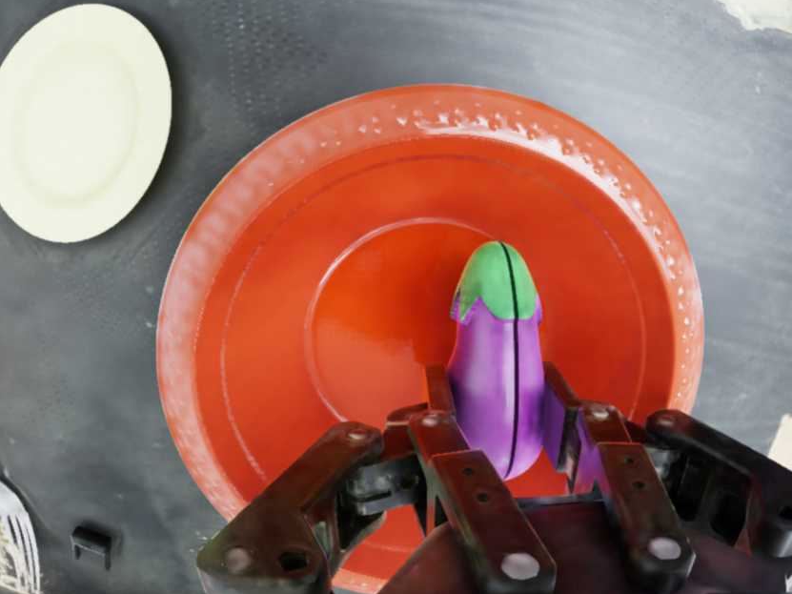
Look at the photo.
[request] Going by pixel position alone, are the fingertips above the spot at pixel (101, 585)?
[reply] yes
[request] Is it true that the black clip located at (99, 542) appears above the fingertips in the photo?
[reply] no
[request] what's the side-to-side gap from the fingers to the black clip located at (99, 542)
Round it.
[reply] left: 19 centimeters
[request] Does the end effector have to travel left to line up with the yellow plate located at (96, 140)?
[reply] yes
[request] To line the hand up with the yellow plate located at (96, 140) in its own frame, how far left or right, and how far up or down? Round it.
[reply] left: 15 centimeters and up: 9 centimeters
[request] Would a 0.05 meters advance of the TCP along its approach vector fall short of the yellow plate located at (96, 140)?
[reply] no
